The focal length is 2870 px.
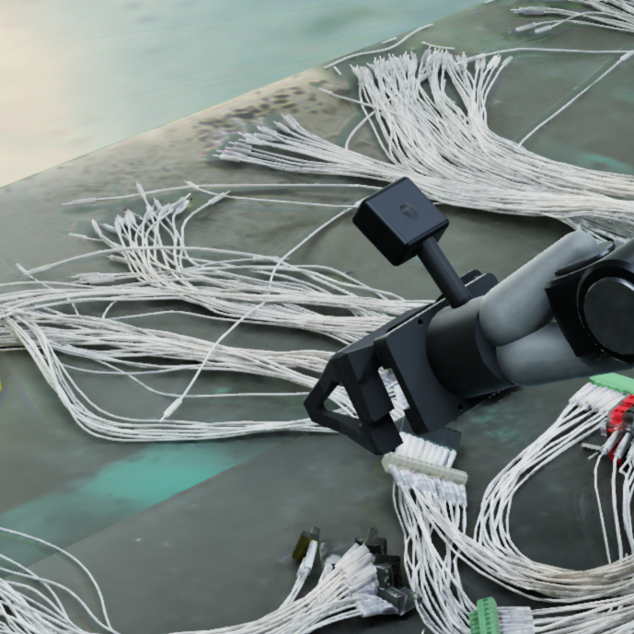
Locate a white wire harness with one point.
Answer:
[364, 577]

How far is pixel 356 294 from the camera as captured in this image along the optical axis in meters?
2.44

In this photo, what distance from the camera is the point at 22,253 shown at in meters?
2.61

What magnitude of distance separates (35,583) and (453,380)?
48.4cm

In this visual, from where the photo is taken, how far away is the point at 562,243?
65.59 inches

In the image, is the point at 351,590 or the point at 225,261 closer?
the point at 351,590

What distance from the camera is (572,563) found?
1995 mm

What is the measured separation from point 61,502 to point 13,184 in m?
0.65

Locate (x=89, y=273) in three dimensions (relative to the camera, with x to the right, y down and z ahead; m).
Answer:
(-0.201, -0.038, 2.535)

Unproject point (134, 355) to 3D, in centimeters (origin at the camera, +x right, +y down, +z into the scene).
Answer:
(-15.1, 3.2, 237.0)

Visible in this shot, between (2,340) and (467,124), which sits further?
(467,124)

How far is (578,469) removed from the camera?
211.3cm

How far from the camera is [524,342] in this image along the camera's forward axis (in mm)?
1675

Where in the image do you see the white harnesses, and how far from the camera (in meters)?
(298, 317), 2.378 meters

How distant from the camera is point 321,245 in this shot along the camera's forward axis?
2.54 meters

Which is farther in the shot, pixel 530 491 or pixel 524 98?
pixel 524 98

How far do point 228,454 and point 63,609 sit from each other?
244mm

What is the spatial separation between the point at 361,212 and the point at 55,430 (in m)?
0.64

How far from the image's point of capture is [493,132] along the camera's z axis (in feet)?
8.83
